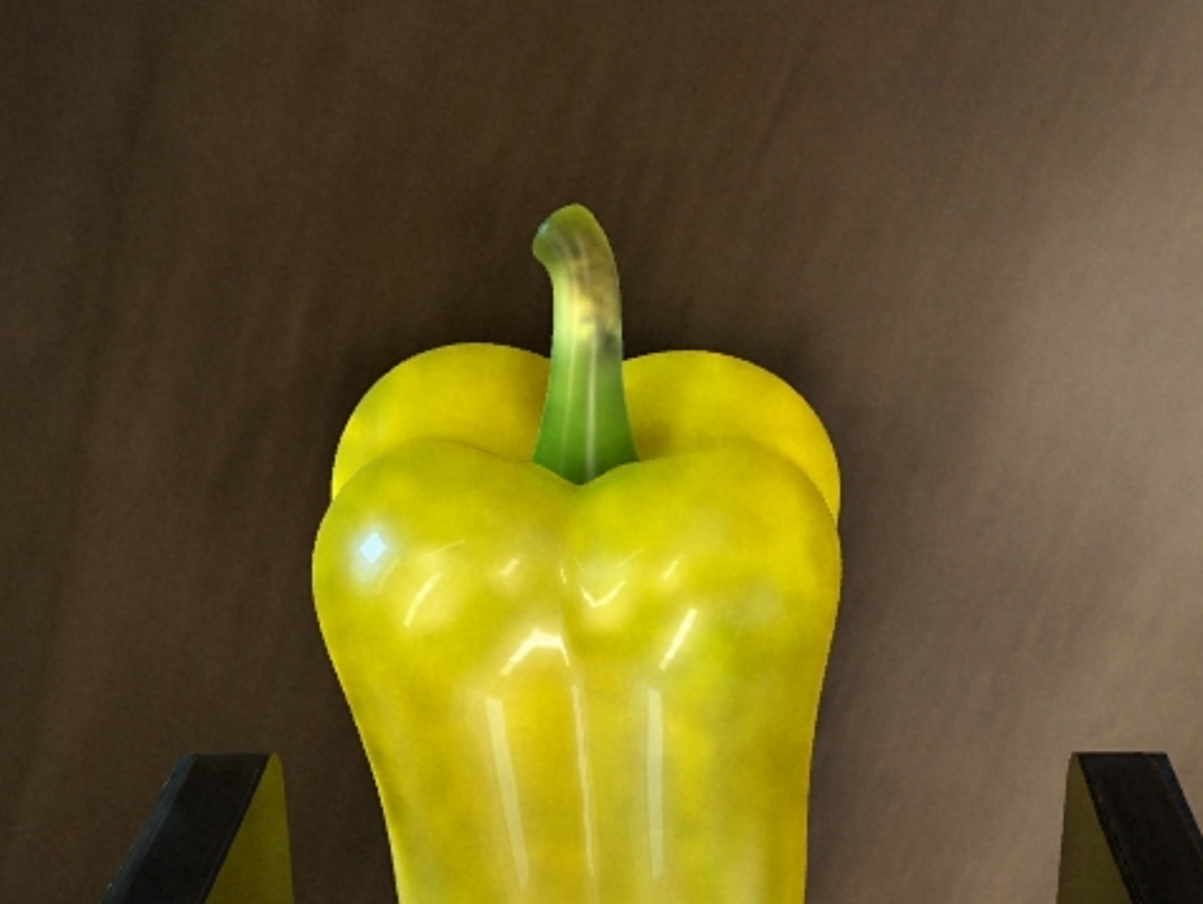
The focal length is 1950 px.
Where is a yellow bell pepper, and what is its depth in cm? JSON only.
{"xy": [579, 648], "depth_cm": 15.0}
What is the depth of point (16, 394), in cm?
18.7
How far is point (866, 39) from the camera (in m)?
0.175
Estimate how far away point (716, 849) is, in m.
0.164
